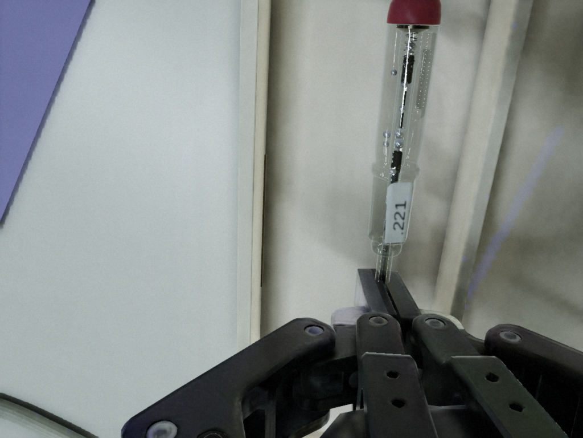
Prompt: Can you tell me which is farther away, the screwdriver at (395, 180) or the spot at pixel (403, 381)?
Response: The screwdriver at (395, 180) is further.

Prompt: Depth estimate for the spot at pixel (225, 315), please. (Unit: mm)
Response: The camera is 218 millimetres from the spot at pixel (225, 315).

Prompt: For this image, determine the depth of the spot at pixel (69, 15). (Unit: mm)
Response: Depth: 168 millimetres.

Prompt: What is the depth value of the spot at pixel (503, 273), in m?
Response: The camera is 0.207 metres from the spot at pixel (503, 273).

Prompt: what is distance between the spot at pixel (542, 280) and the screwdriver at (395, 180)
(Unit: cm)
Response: 11.7 centimetres

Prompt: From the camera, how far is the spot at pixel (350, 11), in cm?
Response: That's 16.8 centimetres.

